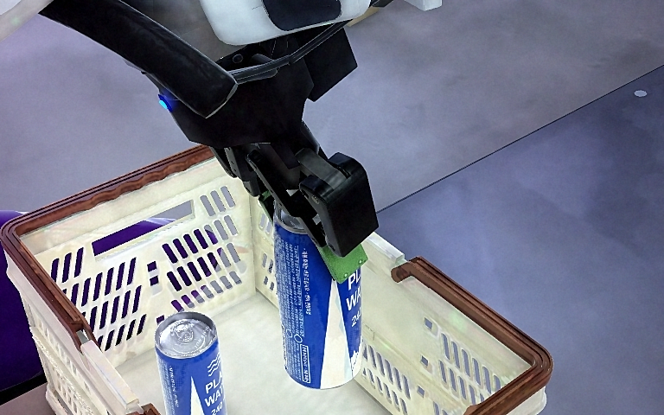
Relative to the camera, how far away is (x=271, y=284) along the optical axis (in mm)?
2243

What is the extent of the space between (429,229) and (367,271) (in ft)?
5.634

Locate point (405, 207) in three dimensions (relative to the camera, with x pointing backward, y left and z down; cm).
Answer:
(-251.0, -21.7, -0.1)

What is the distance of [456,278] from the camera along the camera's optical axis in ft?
7.421

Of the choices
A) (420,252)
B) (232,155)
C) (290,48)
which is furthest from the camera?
(420,252)

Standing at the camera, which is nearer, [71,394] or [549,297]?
[71,394]

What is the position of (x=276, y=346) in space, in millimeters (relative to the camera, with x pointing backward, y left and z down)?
(-868, 57, 141)

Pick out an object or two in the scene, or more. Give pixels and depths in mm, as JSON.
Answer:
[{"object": "can", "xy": [194, 385], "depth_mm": 701}, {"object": "cream shopping basket", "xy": [162, 183], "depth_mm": 774}]

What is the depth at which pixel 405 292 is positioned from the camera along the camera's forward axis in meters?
0.691

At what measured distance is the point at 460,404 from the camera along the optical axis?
0.691m

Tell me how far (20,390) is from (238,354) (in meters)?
0.669

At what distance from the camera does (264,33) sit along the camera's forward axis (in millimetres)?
362

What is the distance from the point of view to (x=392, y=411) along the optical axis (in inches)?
31.01

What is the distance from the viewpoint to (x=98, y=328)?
80.4 cm

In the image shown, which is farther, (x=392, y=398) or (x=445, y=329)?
(x=392, y=398)

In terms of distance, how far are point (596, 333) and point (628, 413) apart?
248 millimetres

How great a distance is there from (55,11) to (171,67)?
5.7 centimetres

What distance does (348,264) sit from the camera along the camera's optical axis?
0.496 meters
